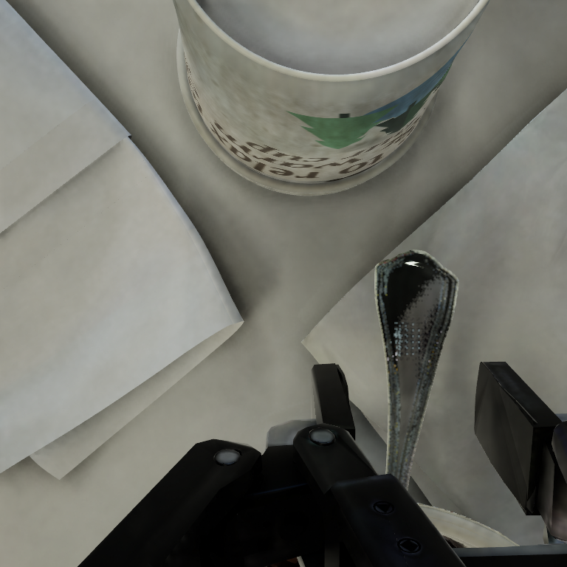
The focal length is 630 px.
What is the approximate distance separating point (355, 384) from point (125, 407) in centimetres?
9.4

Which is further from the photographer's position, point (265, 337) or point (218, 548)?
point (265, 337)

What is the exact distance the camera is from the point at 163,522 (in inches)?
3.83

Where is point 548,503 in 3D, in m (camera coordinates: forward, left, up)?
(0.127, -0.053, -0.044)

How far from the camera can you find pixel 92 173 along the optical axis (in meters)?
0.228

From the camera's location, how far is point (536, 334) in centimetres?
23.0

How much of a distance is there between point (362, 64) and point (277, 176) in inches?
3.98

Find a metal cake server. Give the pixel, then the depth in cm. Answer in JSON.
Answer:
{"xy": [403, 280], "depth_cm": 14.6}

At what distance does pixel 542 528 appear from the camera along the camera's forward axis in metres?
0.246

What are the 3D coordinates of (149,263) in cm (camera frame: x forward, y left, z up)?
(23.3, 5.0, 0.7)

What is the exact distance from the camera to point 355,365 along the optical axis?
0.702ft

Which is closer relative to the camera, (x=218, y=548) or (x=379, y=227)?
(x=218, y=548)

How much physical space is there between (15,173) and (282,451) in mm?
153

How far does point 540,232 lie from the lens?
223 mm

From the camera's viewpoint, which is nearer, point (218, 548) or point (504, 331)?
point (218, 548)

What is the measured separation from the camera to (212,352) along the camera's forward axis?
0.814 ft

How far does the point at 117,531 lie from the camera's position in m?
0.095

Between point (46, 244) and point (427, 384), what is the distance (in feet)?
0.484
